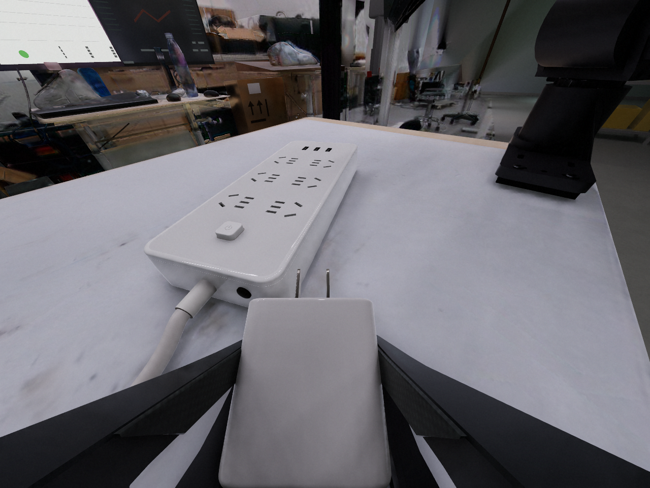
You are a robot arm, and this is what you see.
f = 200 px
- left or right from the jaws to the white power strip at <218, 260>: left
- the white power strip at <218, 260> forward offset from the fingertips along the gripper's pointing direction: 2cm
